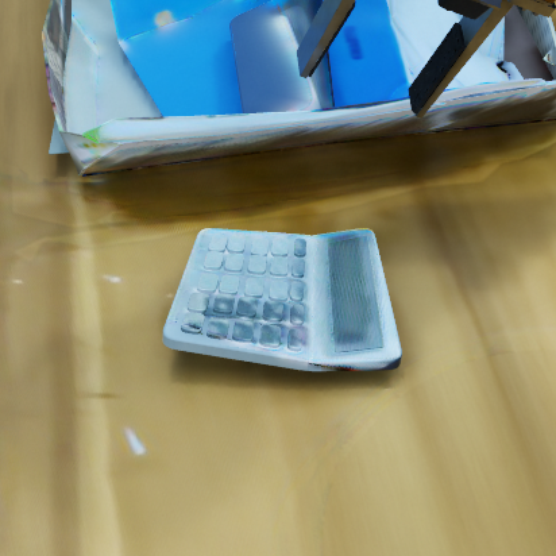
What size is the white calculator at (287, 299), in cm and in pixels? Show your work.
Real size ≈ 12.3 cm
Opposite edges: (174, 299), (389, 299)
Size in the image = 389 - 174 = 215 px
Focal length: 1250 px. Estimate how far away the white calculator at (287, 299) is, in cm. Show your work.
Depth = focal length * real size / size in the image = 1250 * 12.3 / 215 = 71.5 cm
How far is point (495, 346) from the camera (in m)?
0.710
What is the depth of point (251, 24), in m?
0.877
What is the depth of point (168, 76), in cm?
88.6
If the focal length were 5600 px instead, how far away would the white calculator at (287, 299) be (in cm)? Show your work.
Depth = focal length * real size / size in the image = 5600 * 12.3 / 215 = 320.4 cm
